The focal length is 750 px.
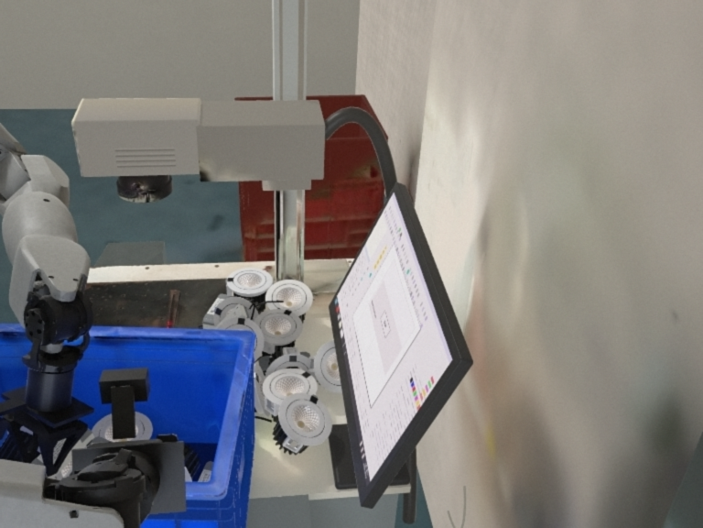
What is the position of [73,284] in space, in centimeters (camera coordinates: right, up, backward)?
(-35.5, -2.6, -95.9)

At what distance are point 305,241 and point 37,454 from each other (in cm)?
183.6

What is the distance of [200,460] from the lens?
3.770 ft

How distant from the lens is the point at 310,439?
44.14 inches

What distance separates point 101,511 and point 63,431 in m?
0.469

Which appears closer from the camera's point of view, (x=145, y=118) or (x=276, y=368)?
(x=145, y=118)

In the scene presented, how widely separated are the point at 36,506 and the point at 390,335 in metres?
0.592

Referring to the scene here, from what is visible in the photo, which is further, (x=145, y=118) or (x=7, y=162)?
(x=7, y=162)

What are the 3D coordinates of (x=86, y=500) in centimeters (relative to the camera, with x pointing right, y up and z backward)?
(-19.6, -17.4, -55.5)

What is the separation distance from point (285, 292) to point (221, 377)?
1.099ft

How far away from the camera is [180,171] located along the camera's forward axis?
3.919ft

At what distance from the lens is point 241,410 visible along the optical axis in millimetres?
950

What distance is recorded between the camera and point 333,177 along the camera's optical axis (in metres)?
2.742

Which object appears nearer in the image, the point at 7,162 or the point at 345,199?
the point at 7,162

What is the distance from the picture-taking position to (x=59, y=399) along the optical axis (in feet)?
3.186

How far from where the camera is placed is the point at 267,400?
1.180 metres

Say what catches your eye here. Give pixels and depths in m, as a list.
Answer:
- black monitor [376, 311]: 1.119 m
- led light [291, 430]: 1.116 m

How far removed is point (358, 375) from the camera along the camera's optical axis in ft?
3.641
